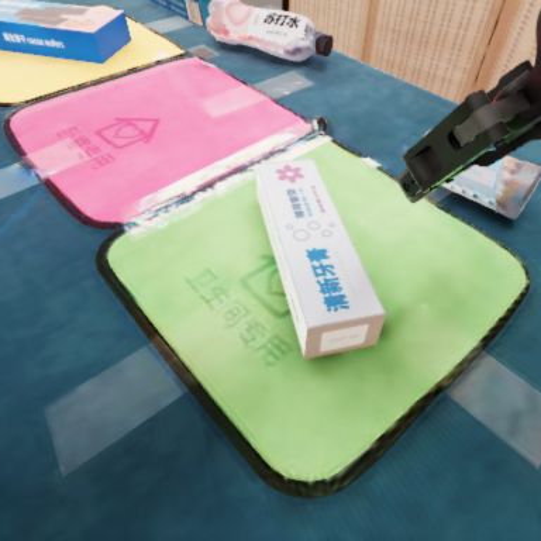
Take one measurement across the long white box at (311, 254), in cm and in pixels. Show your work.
Real size ≈ 6.7 cm
Opposite edges: (277, 265), (353, 243)
Size in pixels = √((353 - 277)² + (265 - 243)²) = 79 px
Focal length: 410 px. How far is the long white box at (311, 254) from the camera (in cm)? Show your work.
Depth = focal length × real size / size in pixels = 410 × 6.7 / 79 = 34.8 cm
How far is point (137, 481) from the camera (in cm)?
25.0
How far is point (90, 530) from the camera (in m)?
0.233
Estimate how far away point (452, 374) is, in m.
0.299
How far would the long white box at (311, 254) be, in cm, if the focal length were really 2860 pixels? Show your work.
Depth = focal length × real size / size in pixels = 2860 × 6.7 / 79 = 242.6 cm
